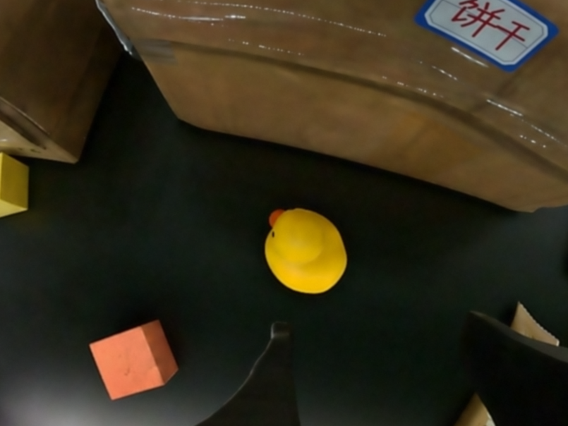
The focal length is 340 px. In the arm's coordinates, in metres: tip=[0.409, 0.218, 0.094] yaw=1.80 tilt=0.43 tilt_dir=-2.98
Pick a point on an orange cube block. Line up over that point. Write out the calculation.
Orange cube block: at (147, 368)
Going straight down, the gripper lands at: (332, 316)
Error right in the picture ≈ -0.106 m
Error up in the picture ≈ -0.026 m
Picture right, in the arm's axes = (cos(yaw), sin(yaw)) = (cos(1.80), sin(1.80)) = (-0.227, 0.974)
Picture up, in the arm's axes = (-sin(yaw), cos(yaw)) = (-0.974, -0.227)
Move = error right × picture right + error up × picture up = -0.106 × (-0.227, 0.974) + (-0.026) × (-0.974, -0.227) = (0.049, -0.097) m
Target = tip + move = (0.409, 0.218) + (0.049, -0.097) = (0.458, 0.121) m
Distance to move = √(0.049² + (-0.097)²) = 0.109 m
Lined up before moving (within 0.02 m)? 0.109 ≥ 0.02, so no
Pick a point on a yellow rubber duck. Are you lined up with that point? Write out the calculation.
Yellow rubber duck: at (305, 244)
Going straight down, the gripper lands at: (332, 316)
Error right in the picture ≈ -0.023 m
Error up in the picture ≈ 0.040 m
Picture right, in the arm's axes = (cos(yaw), sin(yaw)) = (cos(1.80), sin(1.80)) = (-0.227, 0.974)
Picture up, in the arm's axes = (-sin(yaw), cos(yaw)) = (-0.974, -0.227)
Move = error right × picture right + error up × picture up = -0.023 × (-0.227, 0.974) + 0.040 × (-0.974, -0.227) = (-0.034, -0.031) m
Target = tip + move = (0.409, 0.218) + (-0.034, -0.031) = (0.375, 0.187) m
Distance to move = √((-0.034)² + (-0.031)²) = 0.046 m
Lined up (within 0.02 m)? 0.046 ≥ 0.02, so no
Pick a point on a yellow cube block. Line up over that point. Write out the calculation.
Yellow cube block: at (0, 196)
Going straight down, the gripper lands at: (332, 316)
Error right in the picture ≈ -0.217 m
Error up in the picture ≈ 0.072 m
Picture right, in the arm's axes = (cos(yaw), sin(yaw)) = (cos(1.80), sin(1.80)) = (-0.227, 0.974)
Picture up, in the arm's axes = (-sin(yaw), cos(yaw)) = (-0.974, -0.227)
Move = error right × picture right + error up × picture up = -0.217 × (-0.227, 0.974) + 0.072 × (-0.974, -0.227) = (-0.021, -0.228) m
Target = tip + move = (0.409, 0.218) + (-0.021, -0.228) = (0.388, -0.010) m
Distance to move = √((-0.021)² + (-0.228)²) = 0.229 m
Lined up before moving (within 0.02 m)? 0.229 ≥ 0.02, so no
